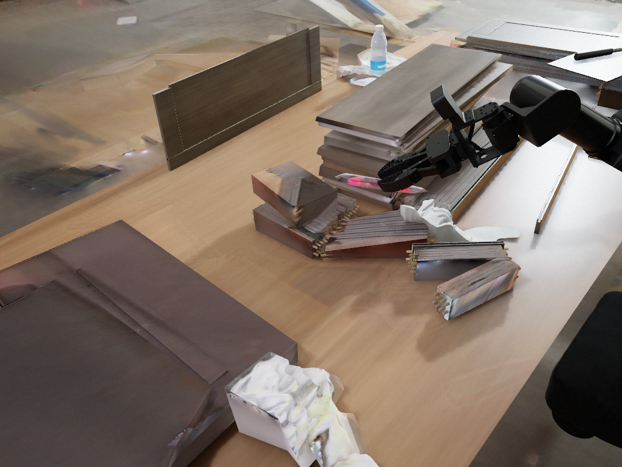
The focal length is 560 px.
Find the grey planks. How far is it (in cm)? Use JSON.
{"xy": [393, 237], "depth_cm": 130.8}
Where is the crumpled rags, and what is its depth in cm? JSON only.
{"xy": [317, 432], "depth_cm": 88.5}
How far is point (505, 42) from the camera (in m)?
2.158
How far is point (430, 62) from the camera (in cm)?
170.8
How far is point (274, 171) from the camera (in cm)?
146.5
